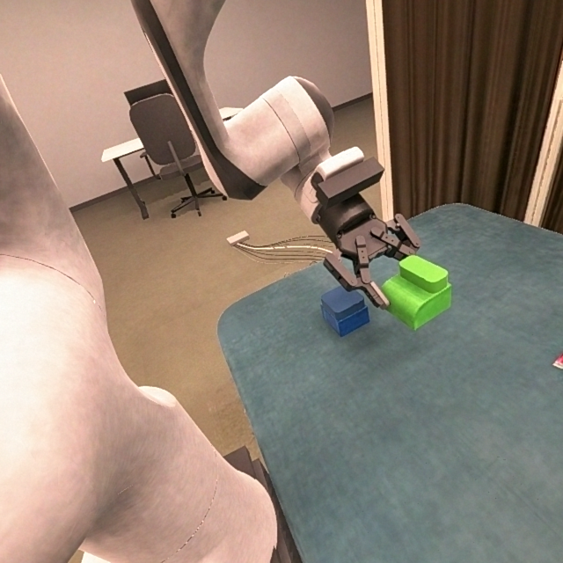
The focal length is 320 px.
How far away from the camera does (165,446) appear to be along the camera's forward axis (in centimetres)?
21.0

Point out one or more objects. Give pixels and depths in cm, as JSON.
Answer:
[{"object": "green block", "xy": [405, 296], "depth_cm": 40.0}, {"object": "blue block", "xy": [342, 307], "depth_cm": 54.6}]

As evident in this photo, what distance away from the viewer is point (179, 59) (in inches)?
11.38

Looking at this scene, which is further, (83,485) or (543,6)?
(543,6)

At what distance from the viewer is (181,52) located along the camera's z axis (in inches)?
11.19

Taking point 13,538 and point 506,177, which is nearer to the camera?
point 13,538

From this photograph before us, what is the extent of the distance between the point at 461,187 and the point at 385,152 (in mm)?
282

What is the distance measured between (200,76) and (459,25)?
2.955 feet

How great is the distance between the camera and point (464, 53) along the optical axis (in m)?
0.869

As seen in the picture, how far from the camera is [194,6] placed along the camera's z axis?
258mm

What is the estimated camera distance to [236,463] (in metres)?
0.423

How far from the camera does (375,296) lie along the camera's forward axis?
42.6 cm

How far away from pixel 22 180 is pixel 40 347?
0.306 feet

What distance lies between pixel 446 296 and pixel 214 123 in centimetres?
34.4

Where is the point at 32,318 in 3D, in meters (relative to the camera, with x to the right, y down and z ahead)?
(-0.099, 0.015, 0.127)

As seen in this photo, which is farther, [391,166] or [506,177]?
[391,166]

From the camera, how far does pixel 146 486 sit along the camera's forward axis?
19.6 centimetres

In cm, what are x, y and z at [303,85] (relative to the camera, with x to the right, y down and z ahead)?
(2.6, -23.7, 38.6)
